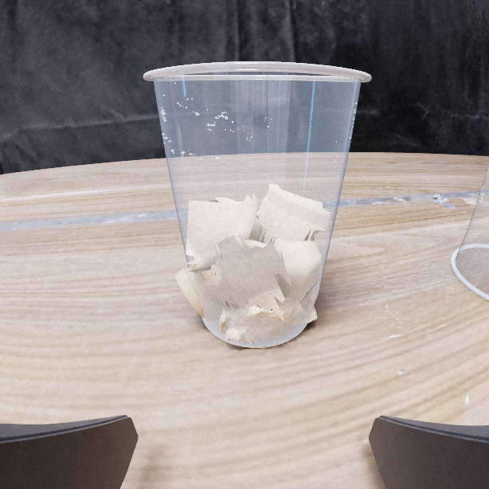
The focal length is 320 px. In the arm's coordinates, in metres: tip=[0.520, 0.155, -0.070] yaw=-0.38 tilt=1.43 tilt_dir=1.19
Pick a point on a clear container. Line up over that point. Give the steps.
Clear container: at (232, 170)
Going straight down, the gripper lands at: (253, 464)
Offset right in the image ~ -0.007 m
Offset up in the image ~ 0.052 m
Image right, in the arm's axes = (cos(yaw), sin(yaw)) = (cos(-0.38), sin(-0.38)) = (0.929, -0.371)
Image up, in the arm's axes = (-sin(yaw), cos(yaw)) = (0.371, 0.929)
Move = offset right * image right + offset up * image up = -0.007 * (0.929, -0.371) + 0.052 * (0.371, 0.929) = (0.013, 0.051) m
Target = tip + move = (0.520, 0.155) + (0.013, 0.051) = (0.533, 0.206) m
Distance to move = sqrt(0.013**2 + 0.051**2) = 0.053 m
Already lined up (within 0.02 m)? 0.053 >= 0.02, so no
